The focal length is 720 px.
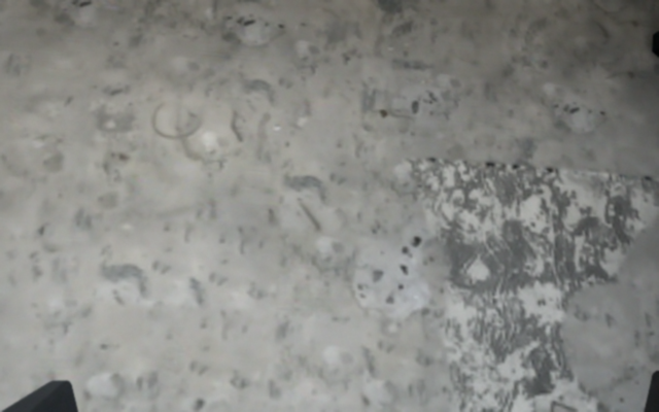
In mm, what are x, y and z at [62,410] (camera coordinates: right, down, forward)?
(-40, 30, 107)

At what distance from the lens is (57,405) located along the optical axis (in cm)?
10.5

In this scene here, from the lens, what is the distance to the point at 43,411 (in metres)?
0.100

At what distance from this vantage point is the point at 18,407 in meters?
0.098

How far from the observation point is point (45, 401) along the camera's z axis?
0.101 meters

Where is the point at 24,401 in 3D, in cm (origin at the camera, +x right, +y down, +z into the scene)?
(-4.3, 2.7, 10.1)

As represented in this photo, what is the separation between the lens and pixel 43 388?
4.15 inches

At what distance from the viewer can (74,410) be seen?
11.2 cm

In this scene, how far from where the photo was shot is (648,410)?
0.111 m

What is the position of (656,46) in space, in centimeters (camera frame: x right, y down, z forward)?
(47.4, -23.1, 104.1)

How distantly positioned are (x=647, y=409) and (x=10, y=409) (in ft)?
0.308

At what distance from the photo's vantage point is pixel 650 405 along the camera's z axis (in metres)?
0.110

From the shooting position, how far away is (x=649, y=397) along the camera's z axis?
4.36 inches
